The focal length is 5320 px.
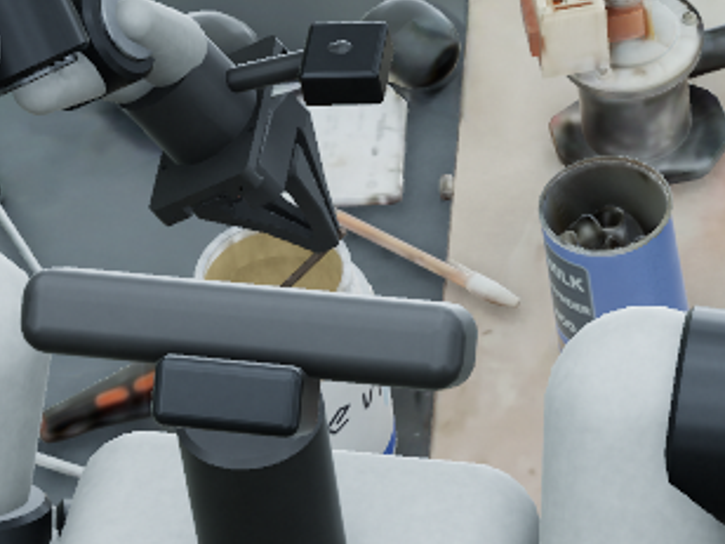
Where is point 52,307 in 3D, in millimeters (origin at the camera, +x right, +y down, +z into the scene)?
(-122, 14, 2093)

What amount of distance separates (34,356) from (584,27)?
827 mm

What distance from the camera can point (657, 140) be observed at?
118.88 inches

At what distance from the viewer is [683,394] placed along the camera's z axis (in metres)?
2.11

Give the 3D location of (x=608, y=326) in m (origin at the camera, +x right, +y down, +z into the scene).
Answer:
(0.099, 0.022, 2.134)

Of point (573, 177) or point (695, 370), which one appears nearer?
point (695, 370)

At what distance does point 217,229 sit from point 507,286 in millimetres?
181

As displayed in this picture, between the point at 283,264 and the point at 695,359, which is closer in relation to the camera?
the point at 695,359

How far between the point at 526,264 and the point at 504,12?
0.21 meters

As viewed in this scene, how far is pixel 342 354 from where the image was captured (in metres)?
2.07

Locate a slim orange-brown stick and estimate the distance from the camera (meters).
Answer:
[368, 231], 3.031 meters

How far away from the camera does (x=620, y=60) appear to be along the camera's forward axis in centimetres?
298.0

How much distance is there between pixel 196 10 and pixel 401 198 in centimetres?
21.1

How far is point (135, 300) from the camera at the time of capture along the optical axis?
2086 millimetres

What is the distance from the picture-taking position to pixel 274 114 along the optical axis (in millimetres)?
2739

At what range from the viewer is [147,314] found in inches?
82.07

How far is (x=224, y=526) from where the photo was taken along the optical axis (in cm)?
212.2
